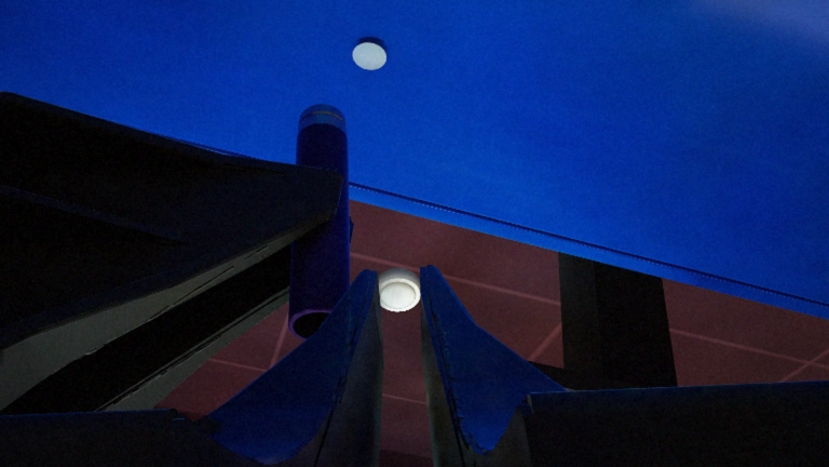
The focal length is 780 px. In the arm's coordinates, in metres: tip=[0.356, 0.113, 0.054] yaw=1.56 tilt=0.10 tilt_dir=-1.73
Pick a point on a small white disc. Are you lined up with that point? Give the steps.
Small white disc: pixel (363, 57)
Going straight down, the gripper lands: above the image
Gap right in the image ≈ -0.026 m
Gap up in the image ≈ -0.059 m
Image right, in the arm's axes = (cos(yaw), sin(yaw)) = (cos(1.56), sin(1.56)) = (0.011, 1.000)
Image up, in the arm's axes = (-sin(yaw), cos(yaw)) = (-1.000, 0.011)
Move = gap right × image right + gap up × image up = -0.026 × (0.011, 1.000) + (-0.059) × (-1.000, 0.011) = (0.059, -0.027) m
Goal = tip + move = (0.356, 0.113) + (0.059, -0.027) = (0.415, 0.086) m
Length of the move = √(0.059² + (-0.027)²) = 0.065 m
Lined up (within 0.02 m)? 0.065 ≥ 0.02, so no
